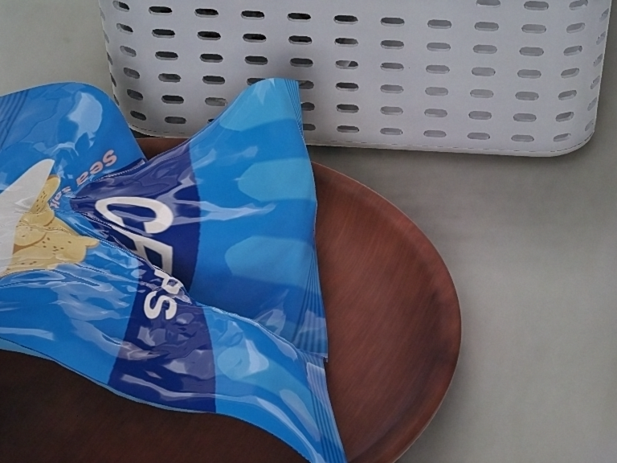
Checking: how far is point column 46, row 261 from my camera right now? Answer in a sentence. -> The distance between the camera and point column 46, row 261 comes out to 56.9 cm.
What's the distance between point column 582, row 309 and point column 46, row 261? Answer in a sentence. -> The real-world distance between point column 582, row 309 and point column 46, row 261 is approximately 13.8 cm.
From the viewpoint of this shot, is point column 327, row 164 under 100 cm away? Reply YES or NO. -> YES.
How much extra distance from the camera does point column 502, row 98 have compared with point column 389, row 445? Answer in a sentence. -> The extra depth of point column 502, row 98 over point column 389, row 445 is 10.5 cm.
how far between point column 327, row 164 and point column 502, row 98
Answer in a sentence. -> A string stretched from point column 327, row 164 to point column 502, row 98 would measure 5.1 cm.
Find the depth of point column 582, row 309. Answer in a sentence. -> Along the camera's viewing axis, point column 582, row 309 is 61.7 cm out.
Check: point column 145, row 170 nearer than 80 cm to camera? Reply YES or NO. -> YES.
depth from camera for point column 150, row 452
Answer in a sentence. -> Judging by eye, point column 150, row 452 is 56.2 cm from the camera.
